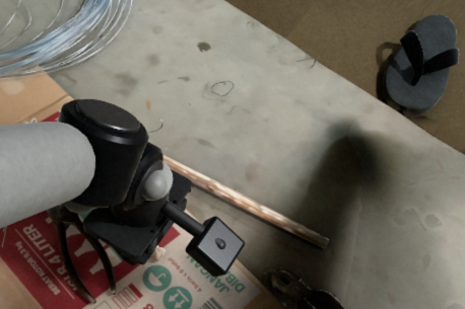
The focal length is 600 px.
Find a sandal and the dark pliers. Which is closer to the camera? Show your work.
Sandal: pixel (425, 47), depth ≈ 111.6 cm
Dark pliers: pixel (60, 211), depth ≈ 68.4 cm
Depths: 68.4 < 111.6
Closer: dark pliers
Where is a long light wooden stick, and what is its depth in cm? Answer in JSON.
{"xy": [253, 206], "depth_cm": 71.3}
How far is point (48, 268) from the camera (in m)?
0.66
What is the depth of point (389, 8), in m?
1.20
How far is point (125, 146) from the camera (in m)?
0.40
